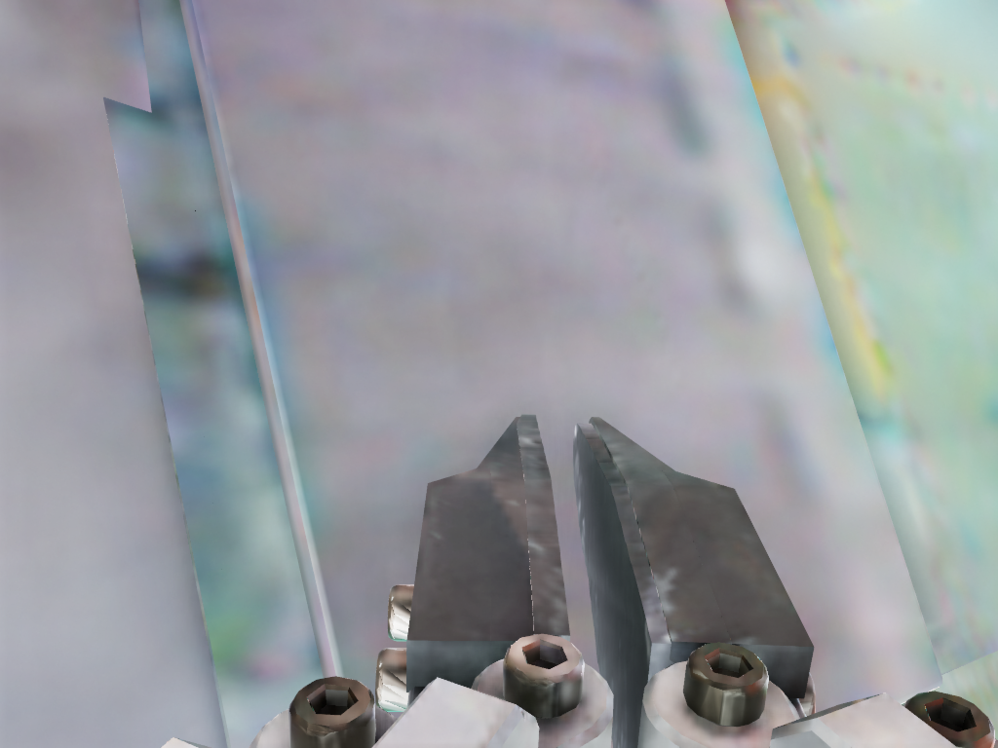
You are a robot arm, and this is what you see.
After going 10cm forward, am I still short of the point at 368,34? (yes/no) No
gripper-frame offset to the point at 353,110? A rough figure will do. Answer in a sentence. The gripper should go 3cm left, 4cm up and 3cm forward.
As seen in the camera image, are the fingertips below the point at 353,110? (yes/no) Yes.
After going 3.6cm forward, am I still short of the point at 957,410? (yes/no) Yes
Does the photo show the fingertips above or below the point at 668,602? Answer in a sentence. The fingertips appear above the point at 668,602 in the photo.
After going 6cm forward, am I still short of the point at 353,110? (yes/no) No
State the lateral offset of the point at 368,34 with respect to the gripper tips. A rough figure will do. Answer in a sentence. I'd say 3cm left.
